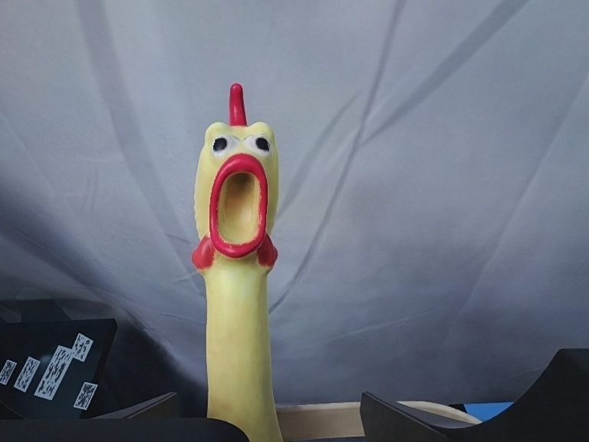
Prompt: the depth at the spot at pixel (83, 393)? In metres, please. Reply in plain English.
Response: Depth: 0.423m.

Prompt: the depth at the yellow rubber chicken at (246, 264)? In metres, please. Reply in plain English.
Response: Depth: 0.135m.

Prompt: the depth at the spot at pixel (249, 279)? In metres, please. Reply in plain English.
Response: Depth: 0.135m.

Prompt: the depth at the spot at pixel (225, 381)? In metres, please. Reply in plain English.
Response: Depth: 0.132m.

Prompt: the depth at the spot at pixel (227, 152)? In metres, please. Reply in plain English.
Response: Depth: 0.128m.

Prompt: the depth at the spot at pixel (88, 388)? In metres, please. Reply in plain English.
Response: Depth: 0.427m.

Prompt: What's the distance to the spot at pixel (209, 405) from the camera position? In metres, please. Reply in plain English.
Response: I'd estimate 0.138m.

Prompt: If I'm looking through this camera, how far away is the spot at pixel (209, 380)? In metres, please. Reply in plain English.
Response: 0.137m, roughly.

